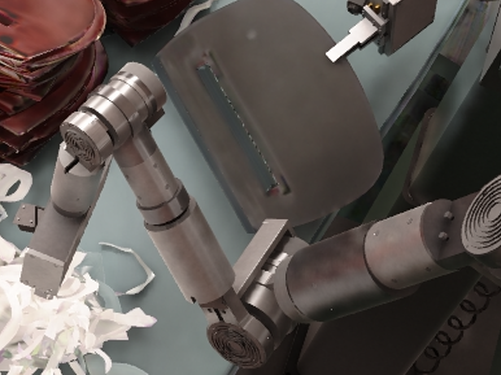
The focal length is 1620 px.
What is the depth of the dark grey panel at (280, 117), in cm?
216.2
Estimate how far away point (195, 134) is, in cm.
209.2
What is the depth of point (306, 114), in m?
2.07
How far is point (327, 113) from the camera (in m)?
2.07
